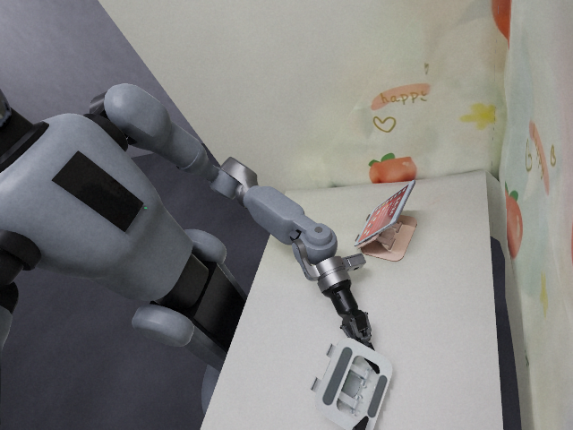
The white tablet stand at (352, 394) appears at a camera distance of 69.8 centimeters.
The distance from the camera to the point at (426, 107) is 81.1 centimeters.
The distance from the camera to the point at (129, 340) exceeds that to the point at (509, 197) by 137.9 centimeters.
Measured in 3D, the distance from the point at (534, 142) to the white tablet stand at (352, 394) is 56.8 centimeters.
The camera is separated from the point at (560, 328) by 42.6 centimeters.
